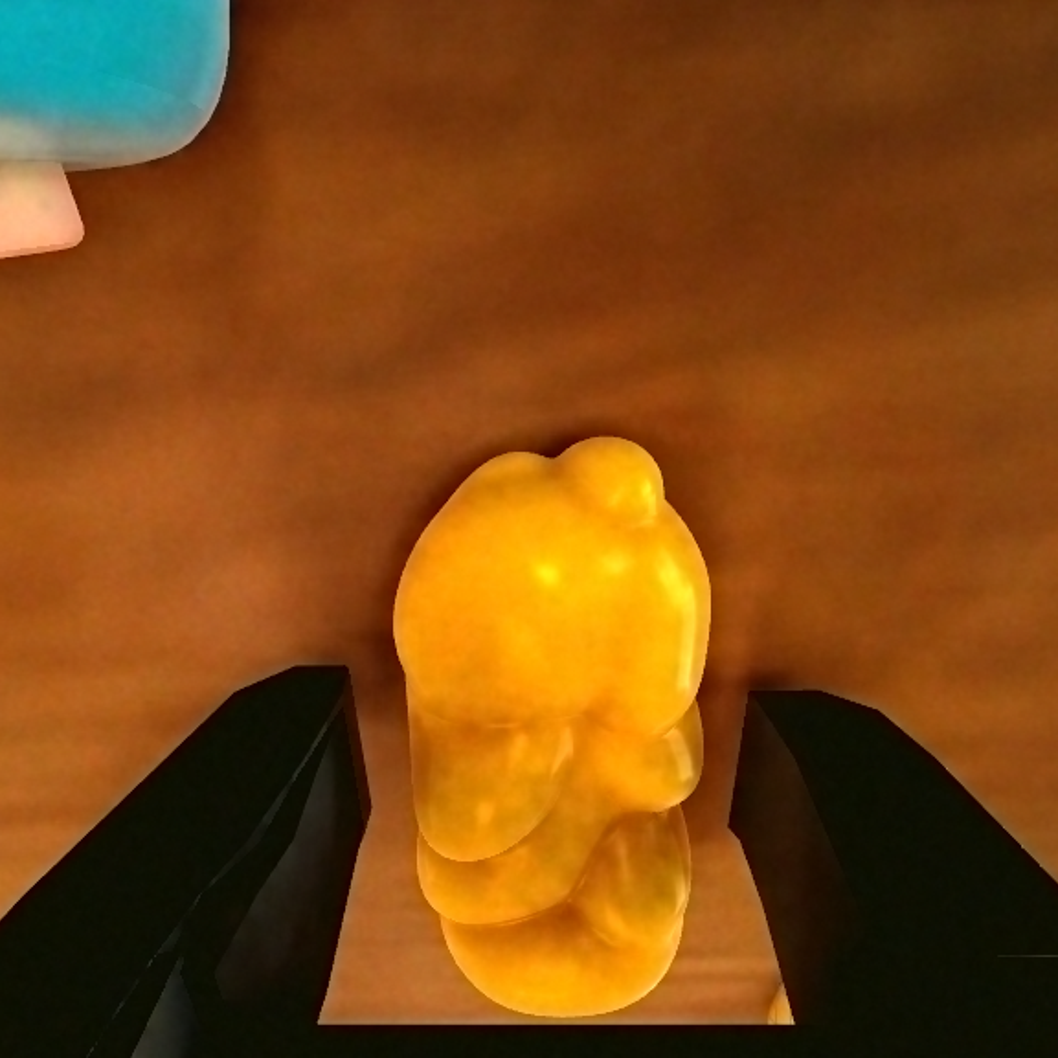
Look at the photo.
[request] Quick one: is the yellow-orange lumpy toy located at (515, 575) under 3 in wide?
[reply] Yes
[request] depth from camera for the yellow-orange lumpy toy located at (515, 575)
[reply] Looking through the camera, the yellow-orange lumpy toy located at (515, 575) is about 2.5 in away.
